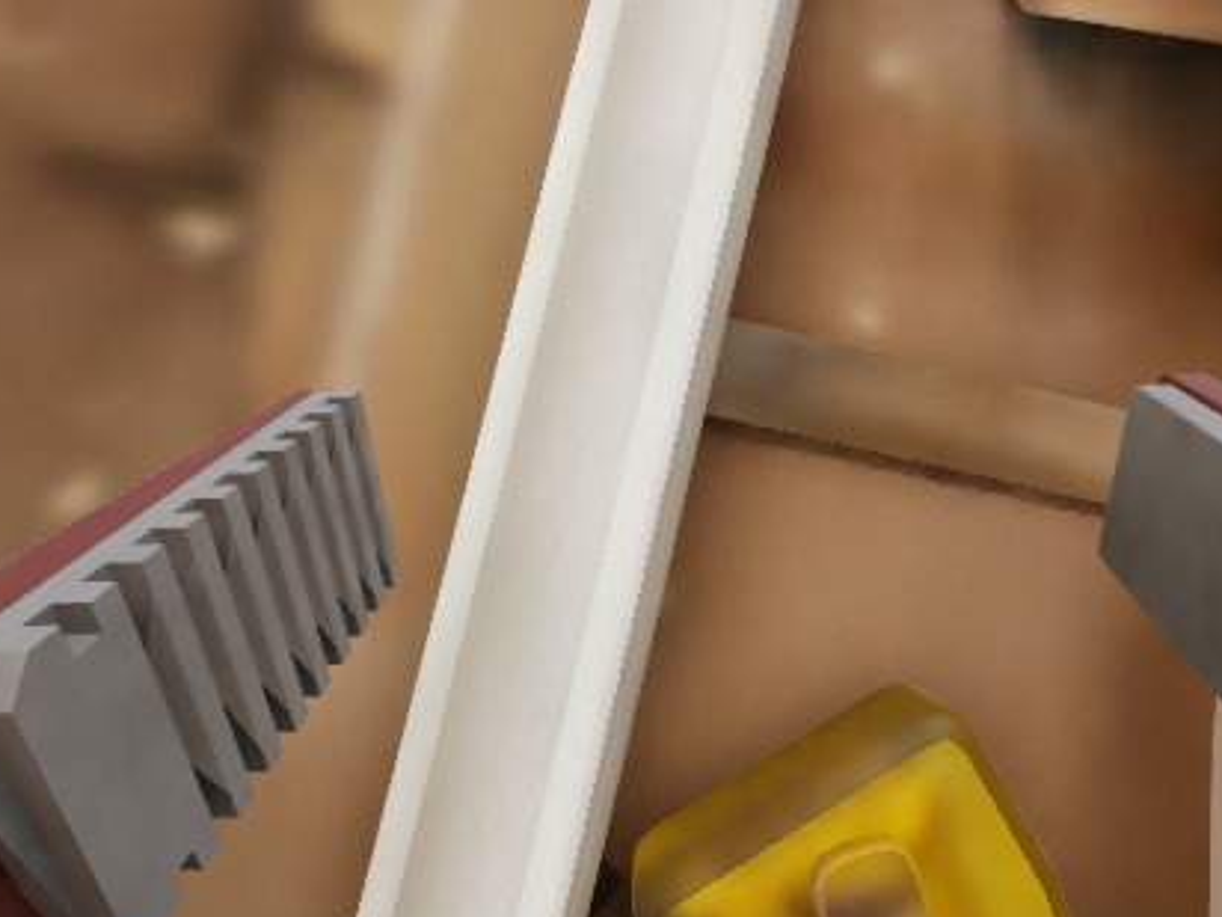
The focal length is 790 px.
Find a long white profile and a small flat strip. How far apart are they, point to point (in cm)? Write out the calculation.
Long white profile: pixel (461, 811), depth ~ 9.9 cm
Small flat strip: pixel (971, 411), depth ~ 14.4 cm
Gap in the image plane ~ 9.6 cm
Depth gap = 14.4 - 9.9 = 4.5 cm
Straight-line distance = sqrt(gap in the image plane**2 + depth gap**2) = sqrt(9.6**2 + 4.5**2) = 10.6 cm
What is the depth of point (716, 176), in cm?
10.8
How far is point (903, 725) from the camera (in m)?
0.122
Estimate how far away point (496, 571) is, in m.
0.101
